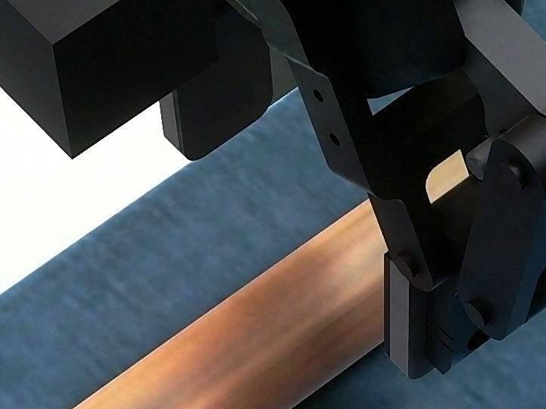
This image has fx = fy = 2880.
Estimate the distance from the camera to the point at 265,169. I need it in cm.
Close to 61.0 cm.

Estimate the camera's range to the point at 529,87. I need it in cm.
43.4 cm or so.

distance from camera to the point at 163,50 in cm?
It's 37.7 cm away.

How far away does the point at 150,241 sit from the point where this was shot in cm?
Estimated at 60.1 cm.

What is the depth value of the point at 205,348 in cm?
55.6 cm from the camera.

